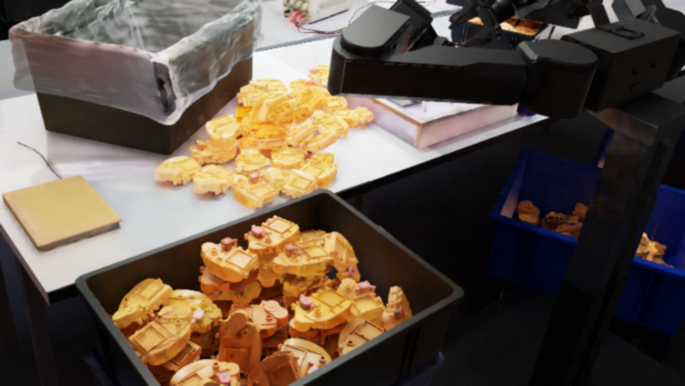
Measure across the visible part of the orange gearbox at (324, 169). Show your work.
Real span ~ 7.5 cm
Edge pixels: (310, 157), (334, 178)
Apparent span = sqrt((334 - 310)**2 + (178 - 157)**2) = 32 px
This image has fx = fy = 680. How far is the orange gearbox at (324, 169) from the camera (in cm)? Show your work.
Depth = focal length * real span / apparent span = 680 * 7.5 / 32 = 159.4 cm
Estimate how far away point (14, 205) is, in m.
1.29
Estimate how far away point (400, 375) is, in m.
1.19
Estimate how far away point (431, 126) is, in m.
1.67
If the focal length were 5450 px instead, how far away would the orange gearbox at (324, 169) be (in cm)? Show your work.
Depth = focal length * real span / apparent span = 5450 * 7.5 / 32 = 1277.3 cm
